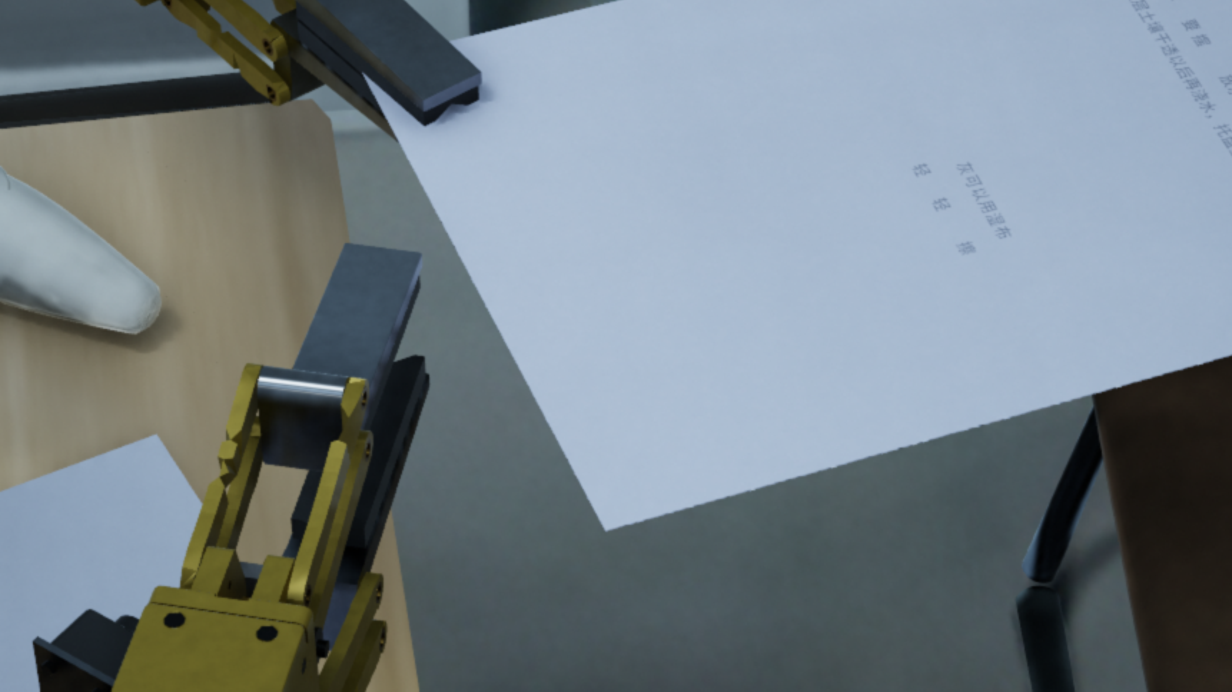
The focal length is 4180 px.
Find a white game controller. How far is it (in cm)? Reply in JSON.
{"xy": [52, 279], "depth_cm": 158.8}
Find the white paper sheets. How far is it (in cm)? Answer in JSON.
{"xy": [697, 225], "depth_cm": 120.5}
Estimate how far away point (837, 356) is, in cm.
116.4
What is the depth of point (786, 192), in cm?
121.7
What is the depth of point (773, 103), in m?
1.25
